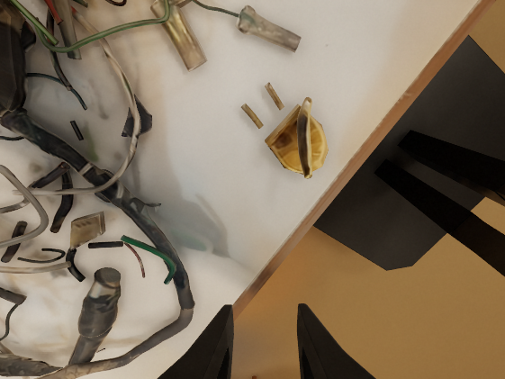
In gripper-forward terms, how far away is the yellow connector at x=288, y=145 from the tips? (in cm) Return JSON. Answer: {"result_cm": 10}
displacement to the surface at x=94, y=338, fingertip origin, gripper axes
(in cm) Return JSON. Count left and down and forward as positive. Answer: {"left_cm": 14, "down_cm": 11, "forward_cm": 9}
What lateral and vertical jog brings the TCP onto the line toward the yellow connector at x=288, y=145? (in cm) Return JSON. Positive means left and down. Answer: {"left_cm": -2, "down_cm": -4}
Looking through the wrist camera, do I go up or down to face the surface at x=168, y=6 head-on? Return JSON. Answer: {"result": "up"}
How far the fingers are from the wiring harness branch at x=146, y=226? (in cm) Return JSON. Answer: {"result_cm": 13}
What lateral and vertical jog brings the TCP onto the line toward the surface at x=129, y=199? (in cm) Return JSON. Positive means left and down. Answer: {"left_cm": 9, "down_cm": -1}
